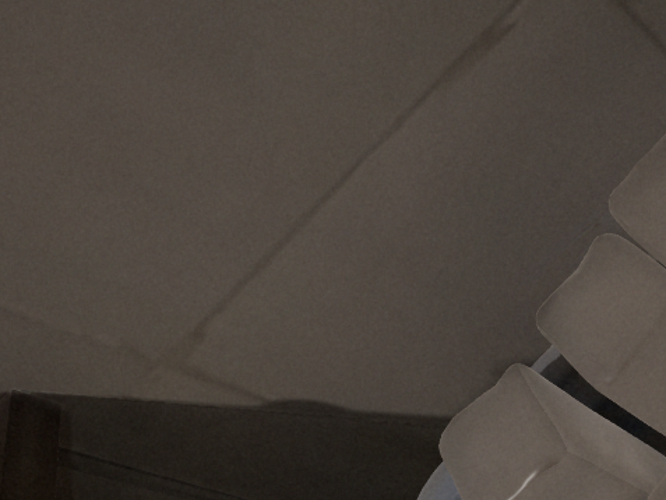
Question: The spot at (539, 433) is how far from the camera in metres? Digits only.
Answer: 0.247

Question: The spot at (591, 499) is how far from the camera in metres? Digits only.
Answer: 0.250

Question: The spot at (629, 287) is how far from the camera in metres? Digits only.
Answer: 0.248

